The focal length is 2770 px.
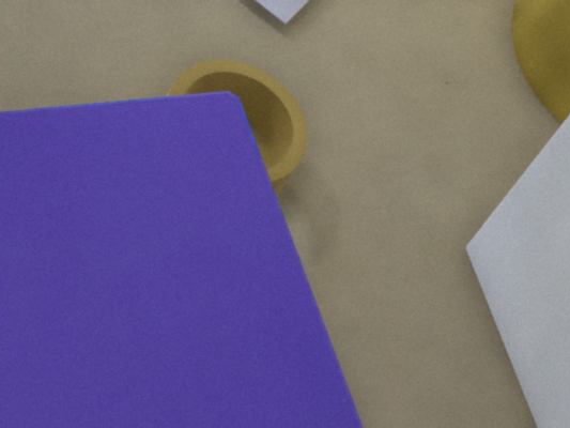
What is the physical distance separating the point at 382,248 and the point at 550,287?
0.144ft

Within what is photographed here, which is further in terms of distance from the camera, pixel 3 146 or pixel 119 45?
pixel 119 45

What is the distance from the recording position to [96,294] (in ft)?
1.83

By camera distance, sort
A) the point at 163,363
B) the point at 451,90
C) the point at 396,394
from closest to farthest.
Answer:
the point at 163,363 < the point at 396,394 < the point at 451,90

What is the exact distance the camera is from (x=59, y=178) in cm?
57.1

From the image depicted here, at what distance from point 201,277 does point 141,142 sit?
1.33 inches

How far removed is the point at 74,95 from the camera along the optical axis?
2.093 feet

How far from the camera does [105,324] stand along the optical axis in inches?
21.87

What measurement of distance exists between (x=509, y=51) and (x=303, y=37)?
5.7cm

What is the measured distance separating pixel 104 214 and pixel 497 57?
158 mm

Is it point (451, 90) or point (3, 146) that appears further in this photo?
point (451, 90)

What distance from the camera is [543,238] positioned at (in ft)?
2.05

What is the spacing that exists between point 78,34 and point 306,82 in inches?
2.25

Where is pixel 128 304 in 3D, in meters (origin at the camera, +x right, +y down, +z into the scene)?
(-0.032, 0.018, 0.560)

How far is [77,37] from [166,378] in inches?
4.79

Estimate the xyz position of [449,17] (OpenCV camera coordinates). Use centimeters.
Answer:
(4.1, -4.9, 69.5)

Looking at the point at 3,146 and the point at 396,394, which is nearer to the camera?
the point at 3,146

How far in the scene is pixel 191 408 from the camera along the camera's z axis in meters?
0.55

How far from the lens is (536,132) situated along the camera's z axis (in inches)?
26.95

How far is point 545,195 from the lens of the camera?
0.62 metres

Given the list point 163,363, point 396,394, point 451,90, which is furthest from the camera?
point 451,90

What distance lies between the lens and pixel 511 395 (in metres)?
0.64

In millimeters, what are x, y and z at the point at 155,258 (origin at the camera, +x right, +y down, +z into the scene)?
(-27, 9, 569)
